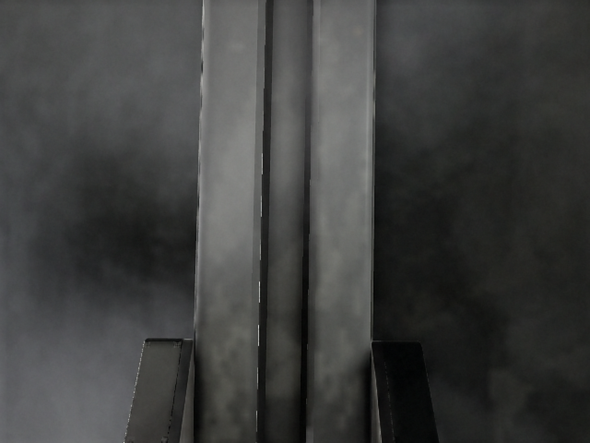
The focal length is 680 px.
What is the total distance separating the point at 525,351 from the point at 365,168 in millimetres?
41

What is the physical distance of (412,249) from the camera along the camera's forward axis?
0.118m

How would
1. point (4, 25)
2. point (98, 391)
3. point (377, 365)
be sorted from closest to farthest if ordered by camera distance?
1. point (377, 365)
2. point (98, 391)
3. point (4, 25)

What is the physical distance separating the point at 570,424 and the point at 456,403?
0.058ft

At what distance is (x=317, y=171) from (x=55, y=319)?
0.095 metres

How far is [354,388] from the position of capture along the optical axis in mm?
93

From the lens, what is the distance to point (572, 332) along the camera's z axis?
105 millimetres

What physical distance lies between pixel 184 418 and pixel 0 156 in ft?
0.379

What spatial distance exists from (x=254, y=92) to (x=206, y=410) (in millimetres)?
44

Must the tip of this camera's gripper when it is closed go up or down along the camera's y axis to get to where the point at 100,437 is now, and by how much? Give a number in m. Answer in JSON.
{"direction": "down", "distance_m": 0.024}

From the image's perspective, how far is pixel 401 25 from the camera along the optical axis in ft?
0.397

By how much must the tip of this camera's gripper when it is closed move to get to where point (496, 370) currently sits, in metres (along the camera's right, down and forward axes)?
(0.034, 0.000, 0.008)

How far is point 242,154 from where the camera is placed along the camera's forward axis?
96mm

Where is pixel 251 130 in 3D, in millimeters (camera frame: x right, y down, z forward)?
(-6, -13, 96)

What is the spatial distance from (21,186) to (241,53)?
9.6 cm

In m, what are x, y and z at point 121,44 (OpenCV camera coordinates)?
(-0.039, -0.040, 0.155)

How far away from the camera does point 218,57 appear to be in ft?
0.317

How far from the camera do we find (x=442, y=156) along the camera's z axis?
0.116m

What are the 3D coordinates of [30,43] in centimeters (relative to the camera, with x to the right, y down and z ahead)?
(-6.6, -4.4, 17.1)

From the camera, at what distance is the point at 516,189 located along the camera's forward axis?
0.110m

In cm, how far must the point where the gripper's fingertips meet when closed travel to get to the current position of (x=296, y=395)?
0.3

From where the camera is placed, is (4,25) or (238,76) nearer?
(238,76)

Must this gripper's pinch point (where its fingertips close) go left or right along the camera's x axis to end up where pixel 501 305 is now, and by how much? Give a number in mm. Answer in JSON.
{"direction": "right", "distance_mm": 35}

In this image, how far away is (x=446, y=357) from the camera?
11.5 centimetres

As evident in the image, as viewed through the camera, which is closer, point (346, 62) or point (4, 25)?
point (346, 62)

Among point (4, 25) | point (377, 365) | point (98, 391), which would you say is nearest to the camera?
point (377, 365)

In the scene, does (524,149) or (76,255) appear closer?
(524,149)
